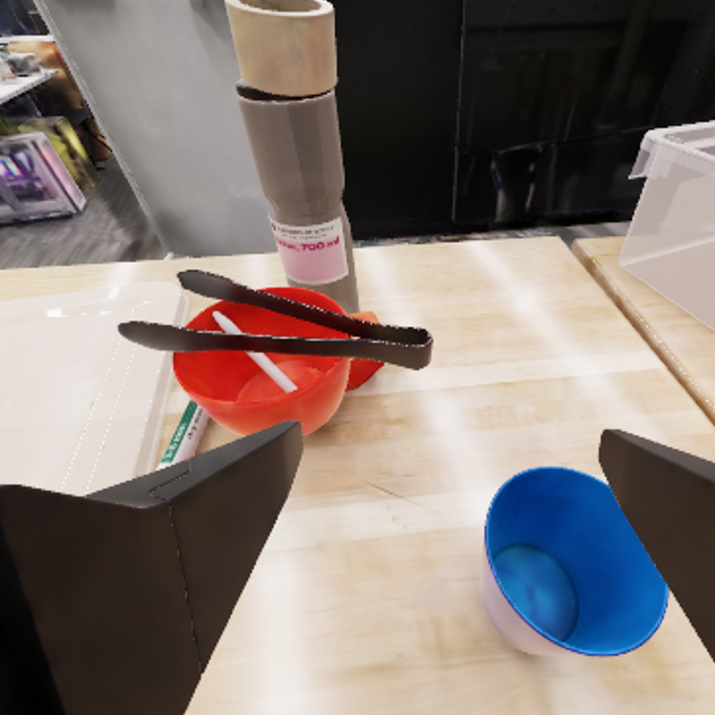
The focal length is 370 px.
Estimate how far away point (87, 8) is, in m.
1.236
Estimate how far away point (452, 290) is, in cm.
48.0
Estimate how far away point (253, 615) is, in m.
0.238
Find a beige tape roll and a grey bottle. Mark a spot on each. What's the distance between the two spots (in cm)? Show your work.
Beige tape roll: pixel (298, 24), depth ≈ 21.9 cm
Grey bottle: pixel (296, 158), depth ≈ 27.7 cm
Offset across the image ≈ 5.1 cm
Depth offset = 27.7 - 21.9 = 5.8 cm
Distance = √(offset across the image² + depth offset²) = √(5.1² + 5.8²) = 7.7 cm
